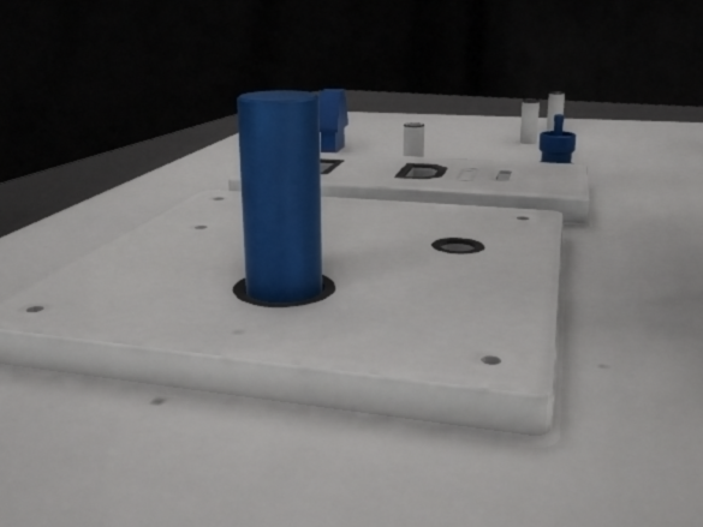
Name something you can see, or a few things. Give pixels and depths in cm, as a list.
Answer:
- small blue connector (560, 148): 30.1 cm
- blue cylinder (268, 199): 15.5 cm

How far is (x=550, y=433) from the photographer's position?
0.13m

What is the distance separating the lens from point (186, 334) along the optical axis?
0.15 meters

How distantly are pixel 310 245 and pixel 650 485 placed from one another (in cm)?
7.6

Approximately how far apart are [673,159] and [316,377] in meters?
0.25

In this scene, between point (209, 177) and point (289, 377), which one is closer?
point (289, 377)

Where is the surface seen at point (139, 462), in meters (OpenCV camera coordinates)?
(-0.033, 0.031, 0.124)

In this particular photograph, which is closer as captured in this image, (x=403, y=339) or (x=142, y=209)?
(x=403, y=339)

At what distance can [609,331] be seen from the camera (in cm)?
16.9

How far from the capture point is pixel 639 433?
131mm

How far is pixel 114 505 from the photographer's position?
0.11 meters

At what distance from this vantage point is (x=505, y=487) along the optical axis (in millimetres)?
118

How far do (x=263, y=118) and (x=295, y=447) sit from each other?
0.06m

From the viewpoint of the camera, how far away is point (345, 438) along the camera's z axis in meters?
0.13

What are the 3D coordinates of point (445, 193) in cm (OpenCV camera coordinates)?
(2.9, -2.2, 24.9)

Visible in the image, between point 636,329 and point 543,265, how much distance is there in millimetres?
24

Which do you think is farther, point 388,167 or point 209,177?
point 209,177

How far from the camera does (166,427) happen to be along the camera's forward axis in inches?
5.24
